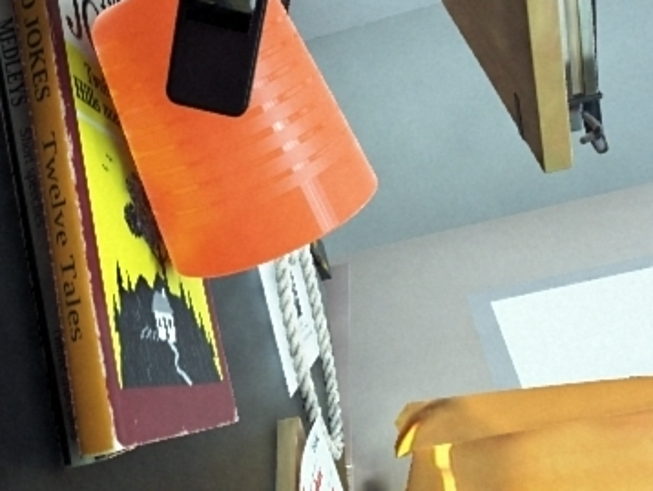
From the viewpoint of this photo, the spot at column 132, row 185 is 252 millimetres away.
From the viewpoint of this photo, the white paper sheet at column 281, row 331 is 558 millimetres away.
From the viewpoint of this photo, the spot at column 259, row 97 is 229 millimetres away.
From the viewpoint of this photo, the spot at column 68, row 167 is 211 millimetres away.
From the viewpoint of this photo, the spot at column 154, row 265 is 254 millimetres away.
